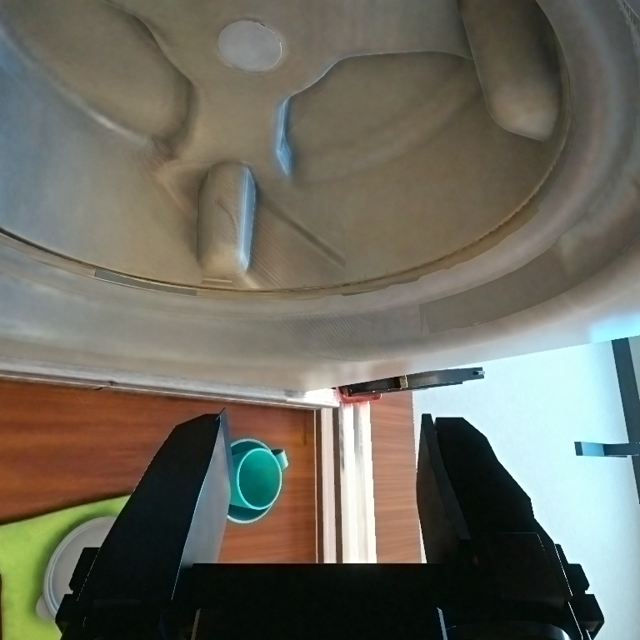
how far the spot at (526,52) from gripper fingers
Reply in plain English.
roughly 14.0 centimeters

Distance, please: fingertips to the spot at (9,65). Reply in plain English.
Approximately 22.4 centimeters.

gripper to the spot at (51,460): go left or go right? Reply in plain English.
Left.

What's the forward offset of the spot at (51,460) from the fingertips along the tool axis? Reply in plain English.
The spot at (51,460) is 12.4 centimeters ahead.

